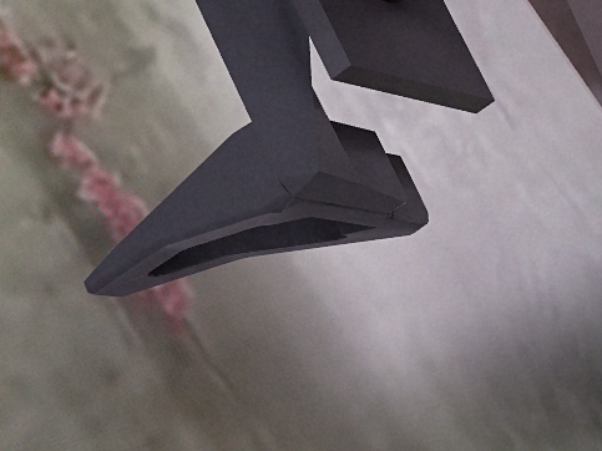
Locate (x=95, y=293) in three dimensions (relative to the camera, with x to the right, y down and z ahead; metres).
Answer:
(-0.050, 0.016, 0.593)

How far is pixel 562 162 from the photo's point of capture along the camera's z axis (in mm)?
971

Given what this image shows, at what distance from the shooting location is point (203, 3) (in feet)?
1.801

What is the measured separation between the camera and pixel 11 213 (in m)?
0.939

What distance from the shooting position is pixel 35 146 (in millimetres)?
947

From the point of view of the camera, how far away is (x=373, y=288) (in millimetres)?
949

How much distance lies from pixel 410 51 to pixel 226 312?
39.3 centimetres

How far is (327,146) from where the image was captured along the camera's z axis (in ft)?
1.759

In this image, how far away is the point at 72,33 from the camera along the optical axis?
96.0cm

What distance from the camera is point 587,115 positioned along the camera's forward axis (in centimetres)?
97.7

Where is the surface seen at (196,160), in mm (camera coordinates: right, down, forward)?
(-41, -25, 953)

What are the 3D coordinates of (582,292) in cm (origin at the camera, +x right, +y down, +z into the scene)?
(10.9, 2.6, 95.8)

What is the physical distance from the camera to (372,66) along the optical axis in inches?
21.05
